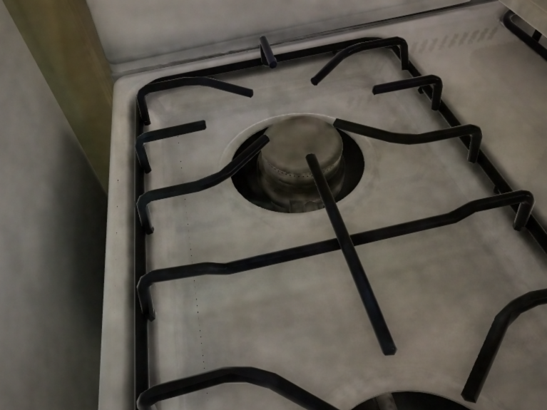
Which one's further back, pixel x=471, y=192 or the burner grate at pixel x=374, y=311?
pixel x=471, y=192
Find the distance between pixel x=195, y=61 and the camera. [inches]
16.3 inches
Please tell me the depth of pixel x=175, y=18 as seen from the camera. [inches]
15.5 inches
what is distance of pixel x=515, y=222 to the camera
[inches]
10.2 inches
